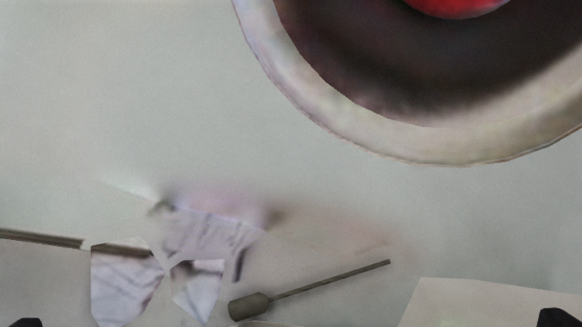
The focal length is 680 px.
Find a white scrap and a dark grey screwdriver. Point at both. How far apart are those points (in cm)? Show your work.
White scrap: at (138, 274), depth ~ 45.1 cm
Dark grey screwdriver: at (261, 305), depth ~ 43.6 cm
Gap across the image ~ 8.5 cm
Depth gap = 45.1 - 43.6 = 1.5 cm
Total distance = sqrt(gap across the image**2 + depth gap**2) = sqrt(8.5**2 + 1.5**2) = 8.6 cm
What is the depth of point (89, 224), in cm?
44.9
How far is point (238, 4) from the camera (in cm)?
19.5
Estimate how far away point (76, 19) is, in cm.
43.3
